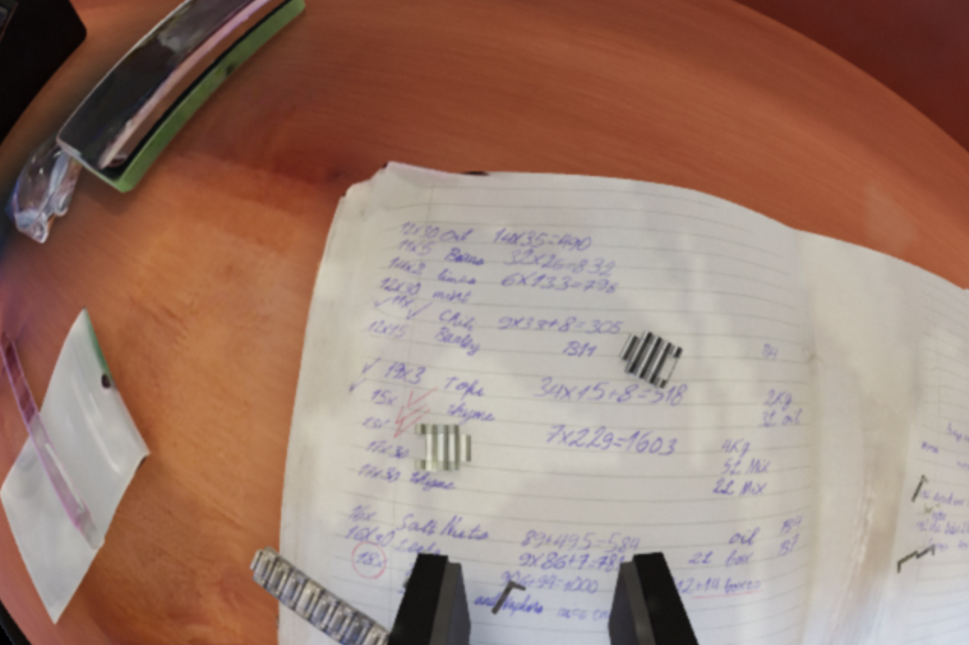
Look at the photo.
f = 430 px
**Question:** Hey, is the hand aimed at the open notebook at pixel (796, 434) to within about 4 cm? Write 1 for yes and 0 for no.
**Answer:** 0

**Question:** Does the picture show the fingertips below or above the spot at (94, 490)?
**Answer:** below

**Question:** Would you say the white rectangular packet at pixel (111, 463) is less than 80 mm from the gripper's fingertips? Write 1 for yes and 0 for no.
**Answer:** 0

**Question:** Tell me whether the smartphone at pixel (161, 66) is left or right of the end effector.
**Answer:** left

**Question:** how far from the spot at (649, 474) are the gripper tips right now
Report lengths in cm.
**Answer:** 4.7 cm

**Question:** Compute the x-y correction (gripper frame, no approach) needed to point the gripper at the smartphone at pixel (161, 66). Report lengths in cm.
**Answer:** left by 19.5 cm, up by 17.2 cm

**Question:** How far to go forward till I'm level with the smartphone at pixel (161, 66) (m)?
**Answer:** 0.101 m

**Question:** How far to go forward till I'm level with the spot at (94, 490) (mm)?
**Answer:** 9 mm

